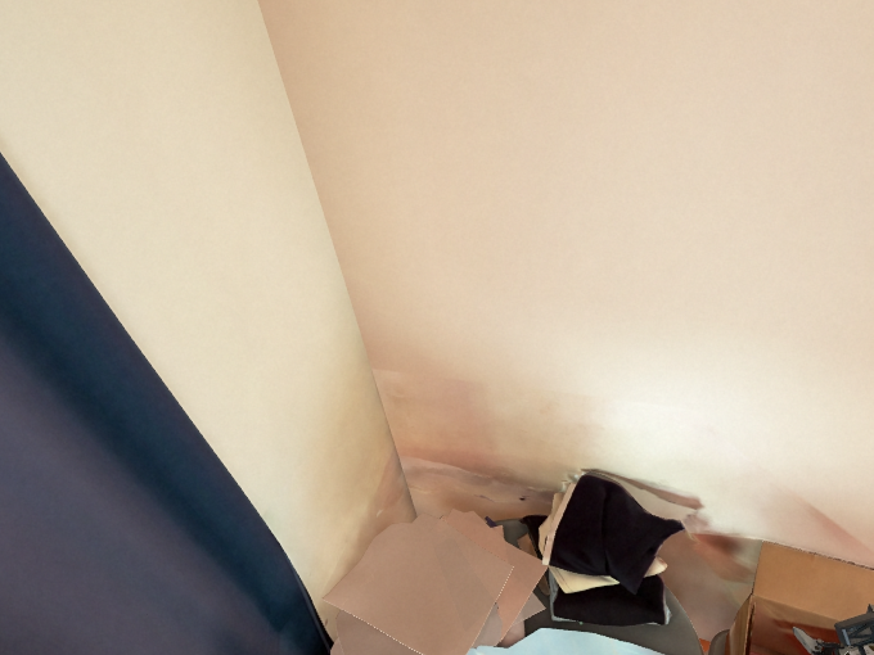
How wide is the large tan sheet @ x=456, y=579?
A. 32 cm
B. 58 cm
A

